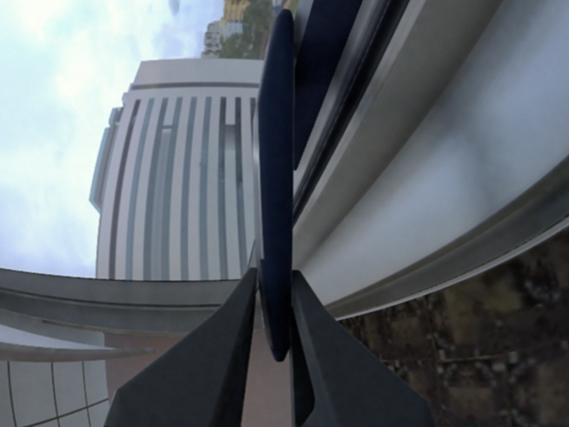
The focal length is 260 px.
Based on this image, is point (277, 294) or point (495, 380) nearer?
point (277, 294)

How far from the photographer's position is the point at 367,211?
167 mm

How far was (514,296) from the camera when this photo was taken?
78.0cm

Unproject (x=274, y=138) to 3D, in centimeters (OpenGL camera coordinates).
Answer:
(-0.4, 2.7, -9.3)

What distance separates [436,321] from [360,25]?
163.2cm

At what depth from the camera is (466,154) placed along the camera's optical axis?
86 millimetres

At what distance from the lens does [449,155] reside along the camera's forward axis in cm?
9.5

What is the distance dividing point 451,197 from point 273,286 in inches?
3.26

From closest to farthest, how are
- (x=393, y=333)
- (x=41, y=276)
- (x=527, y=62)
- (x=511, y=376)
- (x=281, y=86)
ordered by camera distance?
1. (x=527, y=62)
2. (x=281, y=86)
3. (x=41, y=276)
4. (x=511, y=376)
5. (x=393, y=333)

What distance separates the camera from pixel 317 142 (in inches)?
5.59

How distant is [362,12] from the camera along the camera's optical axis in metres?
0.081

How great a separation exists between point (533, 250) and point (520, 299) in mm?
221

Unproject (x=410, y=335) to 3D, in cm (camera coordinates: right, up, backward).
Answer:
(84.6, -82.9, -148.7)

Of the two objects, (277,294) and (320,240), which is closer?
(277,294)

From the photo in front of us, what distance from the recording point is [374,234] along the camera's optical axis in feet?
0.524

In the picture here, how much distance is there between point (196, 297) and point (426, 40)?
2.340 ft

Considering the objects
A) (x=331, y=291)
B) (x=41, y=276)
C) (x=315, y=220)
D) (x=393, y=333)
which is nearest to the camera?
(x=315, y=220)

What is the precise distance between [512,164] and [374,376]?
81 mm

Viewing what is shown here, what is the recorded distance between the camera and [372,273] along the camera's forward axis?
162mm

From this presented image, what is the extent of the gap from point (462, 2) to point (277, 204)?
0.333 feet

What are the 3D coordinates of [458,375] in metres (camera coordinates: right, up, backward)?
(0.961, -0.908, -1.018)

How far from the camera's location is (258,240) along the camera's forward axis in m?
0.094

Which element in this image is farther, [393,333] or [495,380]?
[393,333]
